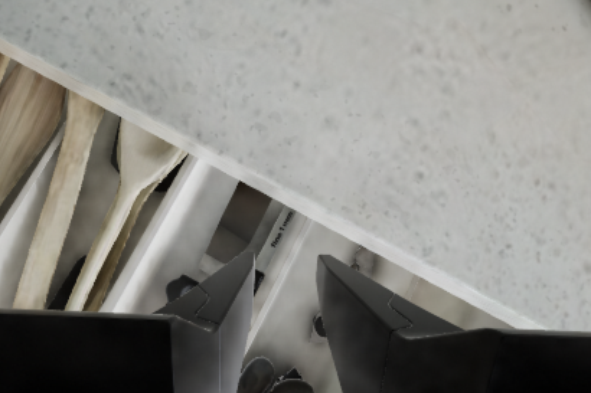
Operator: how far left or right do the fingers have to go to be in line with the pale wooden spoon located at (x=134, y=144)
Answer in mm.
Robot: left: 96
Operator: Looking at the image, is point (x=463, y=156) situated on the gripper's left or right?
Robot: right
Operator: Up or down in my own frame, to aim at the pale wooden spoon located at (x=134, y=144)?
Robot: up
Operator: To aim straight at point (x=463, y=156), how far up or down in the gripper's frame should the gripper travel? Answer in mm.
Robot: up: 36
